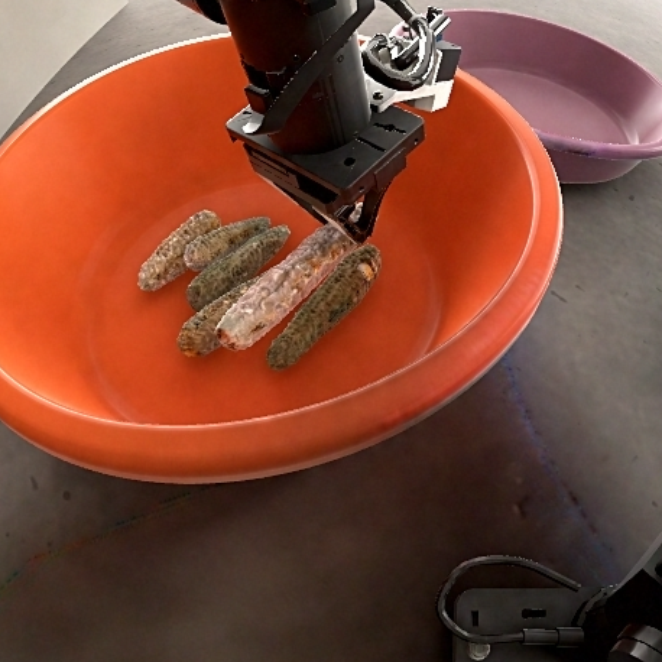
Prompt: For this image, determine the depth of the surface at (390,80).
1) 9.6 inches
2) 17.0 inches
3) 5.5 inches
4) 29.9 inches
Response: 1)

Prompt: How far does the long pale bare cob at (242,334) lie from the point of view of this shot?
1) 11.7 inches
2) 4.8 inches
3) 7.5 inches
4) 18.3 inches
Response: 1)

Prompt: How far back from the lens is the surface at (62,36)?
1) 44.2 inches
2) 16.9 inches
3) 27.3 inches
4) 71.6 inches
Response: 3)

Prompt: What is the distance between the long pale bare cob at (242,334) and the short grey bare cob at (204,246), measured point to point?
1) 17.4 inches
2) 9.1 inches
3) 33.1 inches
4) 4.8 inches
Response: 4)

